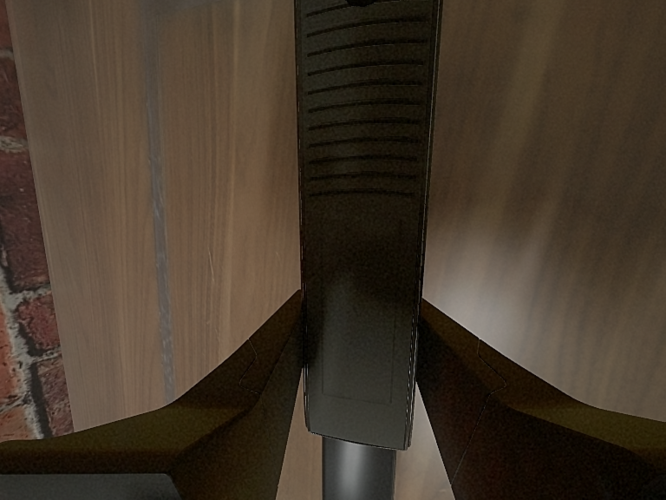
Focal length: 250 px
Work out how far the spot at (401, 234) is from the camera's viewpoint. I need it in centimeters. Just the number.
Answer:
7.0
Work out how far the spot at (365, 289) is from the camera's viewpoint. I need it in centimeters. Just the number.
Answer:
7.5
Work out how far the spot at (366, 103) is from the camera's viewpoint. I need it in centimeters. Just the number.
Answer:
6.5
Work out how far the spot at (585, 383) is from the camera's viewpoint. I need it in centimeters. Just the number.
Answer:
12.1
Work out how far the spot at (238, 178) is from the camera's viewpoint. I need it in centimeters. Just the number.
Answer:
18.8
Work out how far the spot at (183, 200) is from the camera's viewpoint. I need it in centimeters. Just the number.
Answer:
21.7
